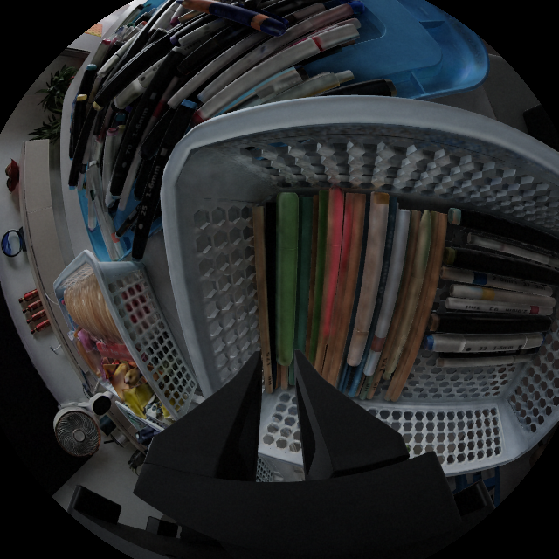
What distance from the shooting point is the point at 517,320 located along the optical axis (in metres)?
0.10

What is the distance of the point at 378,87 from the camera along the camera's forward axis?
83 millimetres

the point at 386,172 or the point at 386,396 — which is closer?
the point at 386,172

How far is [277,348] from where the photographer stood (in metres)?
0.18

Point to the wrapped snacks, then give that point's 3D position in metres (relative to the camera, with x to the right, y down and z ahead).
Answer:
(123, 385), at (-0.181, 0.123, 0.185)

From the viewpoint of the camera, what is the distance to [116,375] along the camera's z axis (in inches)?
7.57

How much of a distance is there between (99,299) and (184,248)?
0.16 m

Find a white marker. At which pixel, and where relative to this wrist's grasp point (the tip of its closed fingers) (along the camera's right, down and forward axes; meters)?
(503, 307), offset (0.180, -0.021, -0.006)

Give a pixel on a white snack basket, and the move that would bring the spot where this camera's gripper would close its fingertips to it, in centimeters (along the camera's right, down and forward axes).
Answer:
(107, 273), offset (-17.1, -4.8, 5.8)

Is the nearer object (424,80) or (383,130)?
(383,130)

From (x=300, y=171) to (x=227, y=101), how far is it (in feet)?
0.25

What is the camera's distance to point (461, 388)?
0.490ft

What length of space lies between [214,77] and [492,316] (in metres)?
0.28

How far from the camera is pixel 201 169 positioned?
0.10 m

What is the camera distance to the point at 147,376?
18.0cm

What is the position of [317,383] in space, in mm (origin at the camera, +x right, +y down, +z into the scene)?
(13, 37, 70)

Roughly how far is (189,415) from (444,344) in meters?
0.17

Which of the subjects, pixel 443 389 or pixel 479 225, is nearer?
pixel 479 225

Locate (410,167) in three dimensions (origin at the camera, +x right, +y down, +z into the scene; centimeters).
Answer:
(6.2, -5.3, 8.0)

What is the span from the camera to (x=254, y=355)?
100 millimetres
